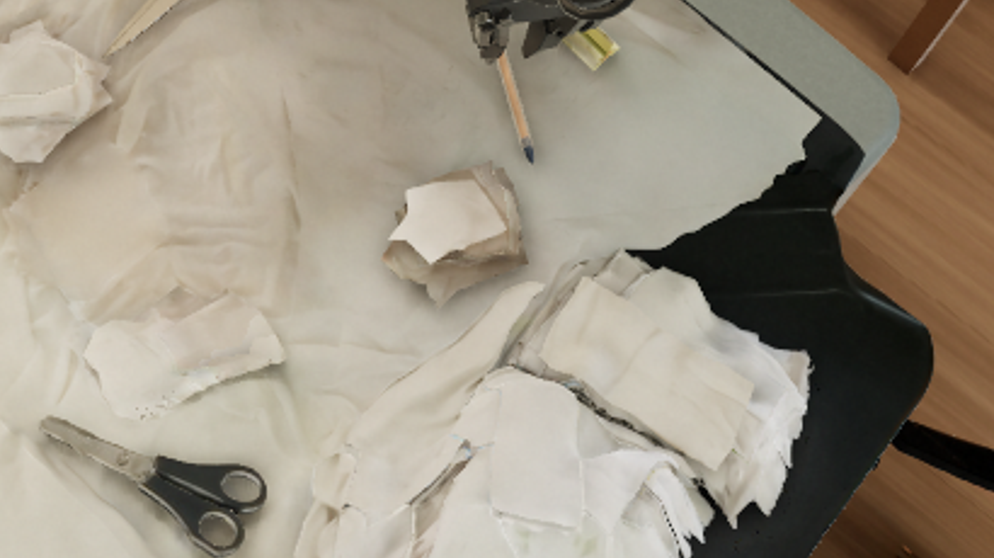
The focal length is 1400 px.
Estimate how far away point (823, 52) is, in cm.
151.5
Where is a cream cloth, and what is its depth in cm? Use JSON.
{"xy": [633, 382], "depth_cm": 81.9}
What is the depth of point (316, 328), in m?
0.843
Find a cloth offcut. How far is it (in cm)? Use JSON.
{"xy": [527, 484], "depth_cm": 74.9}
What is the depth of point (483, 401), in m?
0.794
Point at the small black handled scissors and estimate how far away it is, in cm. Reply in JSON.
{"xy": [202, 498], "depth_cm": 77.5}
